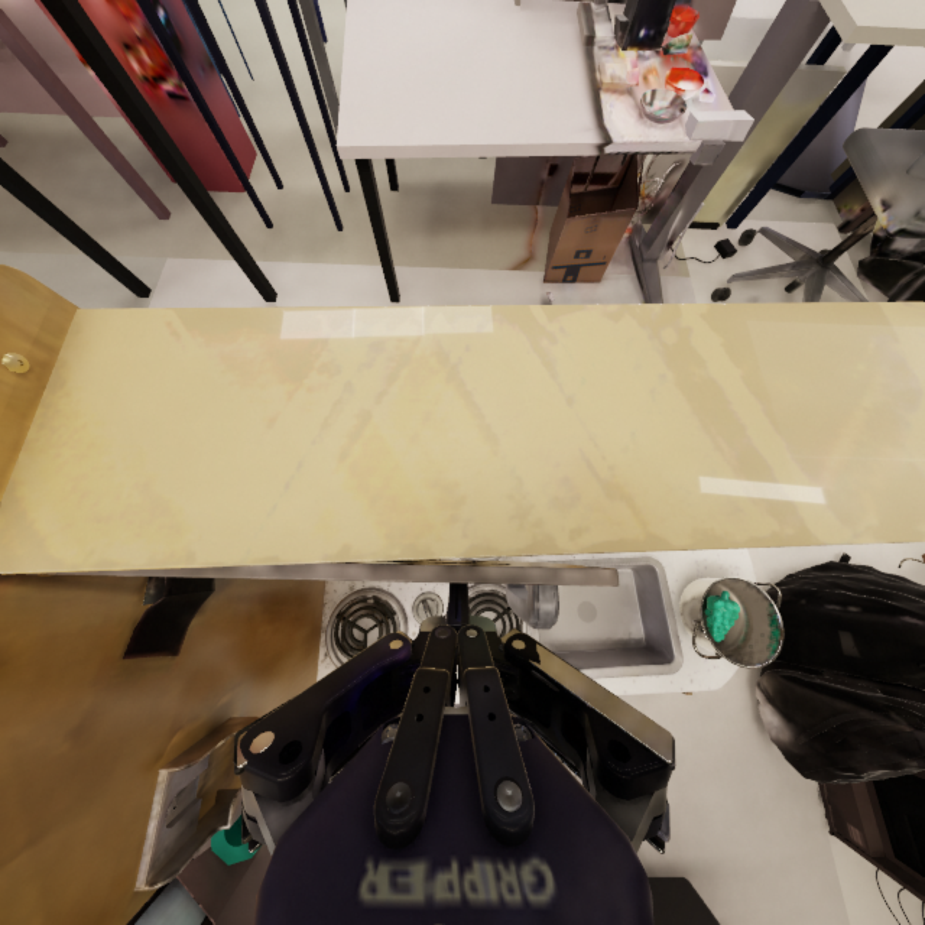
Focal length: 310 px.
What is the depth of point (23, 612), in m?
0.161
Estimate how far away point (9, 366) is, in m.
0.157
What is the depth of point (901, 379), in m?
0.187
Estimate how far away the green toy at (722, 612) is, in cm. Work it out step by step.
Physical size ≈ 7.8 cm
Edges: (722, 591), (722, 640)
Size in pixels = 640 − 591 = 49 px
Depth = focal length × physical size / size in pixels = 310 × 7.8 / 49 = 49.3 cm
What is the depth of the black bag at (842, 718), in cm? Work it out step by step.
Physical size ≈ 26.6 cm
Edges: (823, 783), (853, 683)
Size in pixels = √((853 − 823)² + (783 − 683)²) = 104 px
Depth = focal length × physical size / size in pixels = 310 × 26.6 / 104 = 79.3 cm
